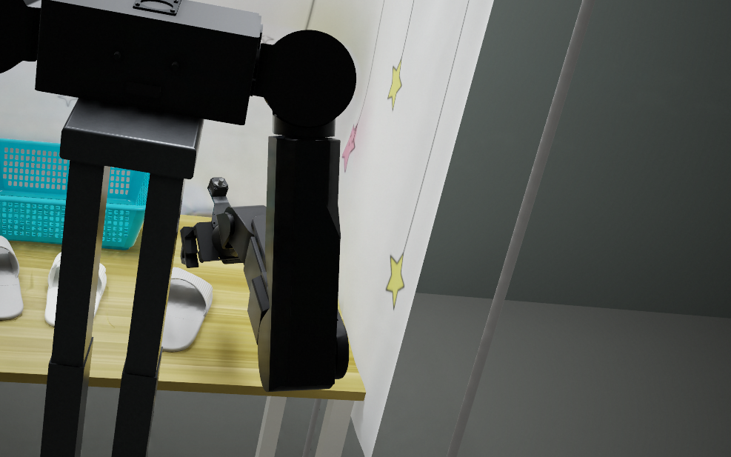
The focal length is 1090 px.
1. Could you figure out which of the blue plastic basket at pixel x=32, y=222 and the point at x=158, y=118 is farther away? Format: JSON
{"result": "blue plastic basket at pixel x=32, y=222"}
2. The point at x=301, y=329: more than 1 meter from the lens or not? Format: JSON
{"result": true}
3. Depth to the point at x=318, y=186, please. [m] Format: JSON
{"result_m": 1.38}
